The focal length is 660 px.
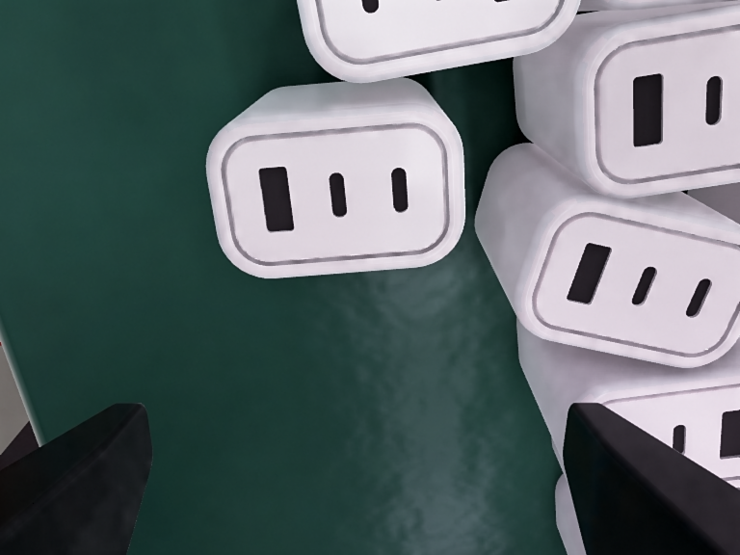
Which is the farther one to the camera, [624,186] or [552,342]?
[552,342]

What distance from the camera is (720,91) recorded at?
0.354ft

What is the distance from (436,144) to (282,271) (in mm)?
35

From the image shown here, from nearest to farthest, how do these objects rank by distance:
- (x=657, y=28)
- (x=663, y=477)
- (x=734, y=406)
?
(x=663, y=477) → (x=657, y=28) → (x=734, y=406)

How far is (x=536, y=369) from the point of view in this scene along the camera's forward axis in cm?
15.8

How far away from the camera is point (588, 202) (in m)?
0.11

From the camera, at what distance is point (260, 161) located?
111 millimetres

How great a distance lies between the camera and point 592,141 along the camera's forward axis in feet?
0.36

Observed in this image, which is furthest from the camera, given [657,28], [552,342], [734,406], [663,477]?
[552,342]

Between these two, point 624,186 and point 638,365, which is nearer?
point 624,186

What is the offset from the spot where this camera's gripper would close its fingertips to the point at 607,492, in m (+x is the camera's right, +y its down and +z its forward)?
(0.031, 0.003, -0.017)

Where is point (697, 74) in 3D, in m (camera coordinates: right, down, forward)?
(0.053, -0.033, 0.106)

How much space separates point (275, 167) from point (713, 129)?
74 mm

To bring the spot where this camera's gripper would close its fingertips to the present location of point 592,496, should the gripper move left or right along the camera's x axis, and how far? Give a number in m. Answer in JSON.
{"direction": "right", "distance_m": 0.031}

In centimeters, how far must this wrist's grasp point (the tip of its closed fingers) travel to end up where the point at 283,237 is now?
3.8

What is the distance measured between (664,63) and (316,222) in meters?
0.06

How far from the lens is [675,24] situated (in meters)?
0.10

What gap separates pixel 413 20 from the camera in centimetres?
10.3

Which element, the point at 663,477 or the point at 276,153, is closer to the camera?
the point at 663,477

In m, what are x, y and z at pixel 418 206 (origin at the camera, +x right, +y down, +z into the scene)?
(0.008, -0.012, 0.114)

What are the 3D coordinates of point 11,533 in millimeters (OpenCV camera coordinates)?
(-35, 25, 63)

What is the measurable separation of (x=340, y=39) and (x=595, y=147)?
0.05 meters

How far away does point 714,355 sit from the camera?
12.5 cm

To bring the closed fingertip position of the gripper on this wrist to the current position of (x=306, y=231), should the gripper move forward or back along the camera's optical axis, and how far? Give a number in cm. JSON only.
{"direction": "forward", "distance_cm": 1.9}

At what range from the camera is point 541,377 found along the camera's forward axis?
0.15m

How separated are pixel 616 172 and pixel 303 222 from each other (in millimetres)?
55

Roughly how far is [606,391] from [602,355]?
12mm
